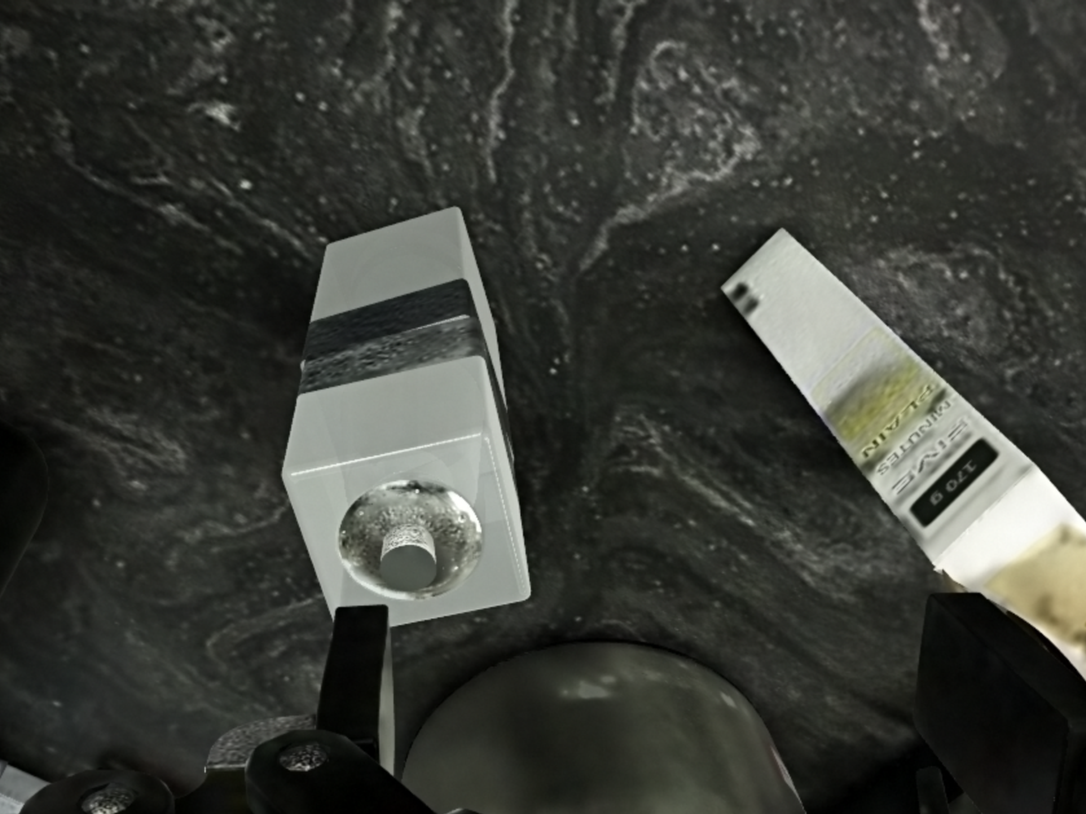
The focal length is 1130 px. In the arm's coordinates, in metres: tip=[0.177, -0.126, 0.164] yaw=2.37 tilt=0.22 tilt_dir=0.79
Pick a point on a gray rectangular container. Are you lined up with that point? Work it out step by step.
Gray rectangular container: pixel (385, 381)
Where the gripper would land: (526, 198)
Error right in the picture ~ -0.042 m
Error up in the picture ~ -0.007 m
Picture right, in the arm's axes = (cos(yaw), sin(yaw)) = (cos(2.37), sin(2.37)) = (-0.717, 0.697)
Picture up, in the arm's axes = (-sin(yaw), cos(yaw)) = (-0.697, -0.717)
Move = error right * picture right + error up * picture up = -0.042 * (-0.717, 0.697) + (-0.007) * (-0.697, -0.717) = (0.035, -0.024) m
Target = tip + move = (0.177, -0.126) + (0.035, -0.024) = (0.212, -0.150) m
Distance to move = sqrt(0.035**2 + (-0.024)**2) = 0.042 m
Lined up (within 0.02 m)? 0.042 >= 0.02, so no
